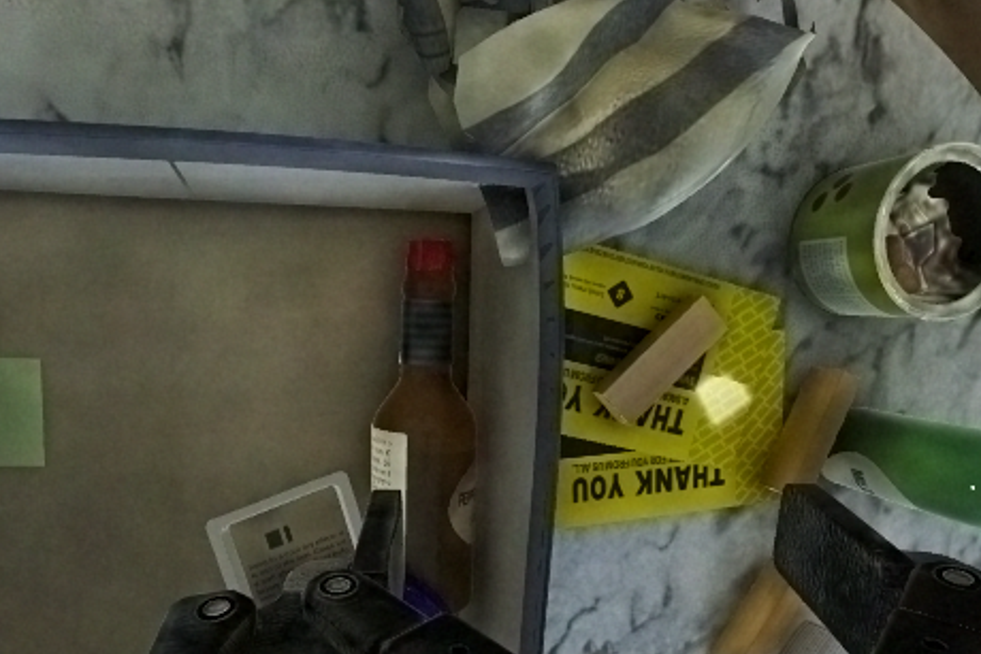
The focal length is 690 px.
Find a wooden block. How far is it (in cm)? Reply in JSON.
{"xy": [640, 367], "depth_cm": 36.0}
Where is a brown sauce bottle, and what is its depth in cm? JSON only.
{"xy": [431, 414], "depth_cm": 31.1}
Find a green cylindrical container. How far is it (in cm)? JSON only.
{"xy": [918, 199], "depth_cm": 34.9}
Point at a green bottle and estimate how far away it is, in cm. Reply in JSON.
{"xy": [954, 469], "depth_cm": 32.8}
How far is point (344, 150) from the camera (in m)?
0.22
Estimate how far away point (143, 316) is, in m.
0.32
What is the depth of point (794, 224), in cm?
38.4
